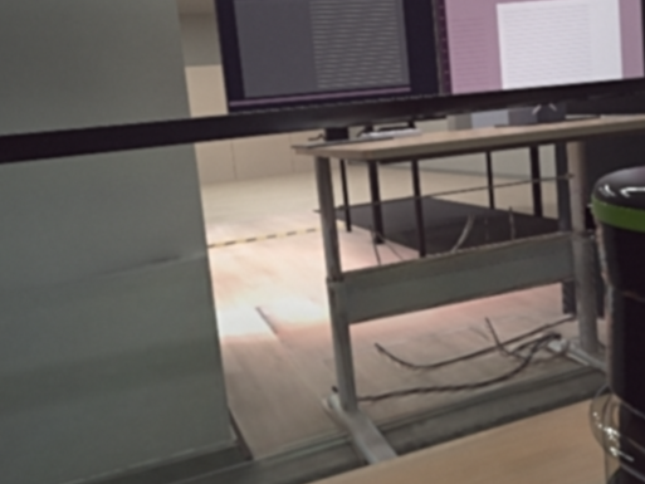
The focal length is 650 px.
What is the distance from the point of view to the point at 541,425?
0.35m

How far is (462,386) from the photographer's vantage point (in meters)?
1.77

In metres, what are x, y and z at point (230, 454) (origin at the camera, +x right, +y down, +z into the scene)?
(-0.208, 0.497, 1.593)

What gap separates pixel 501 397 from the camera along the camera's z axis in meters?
1.67

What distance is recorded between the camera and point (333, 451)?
4.968 ft

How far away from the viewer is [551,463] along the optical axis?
1.024 feet

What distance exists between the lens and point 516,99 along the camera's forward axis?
957 millimetres

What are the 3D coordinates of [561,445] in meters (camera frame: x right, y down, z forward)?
(0.122, 0.102, 0.326)

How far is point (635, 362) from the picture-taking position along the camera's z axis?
0.09 metres

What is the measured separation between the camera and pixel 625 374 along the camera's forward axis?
9.5 cm

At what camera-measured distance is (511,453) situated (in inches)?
12.84
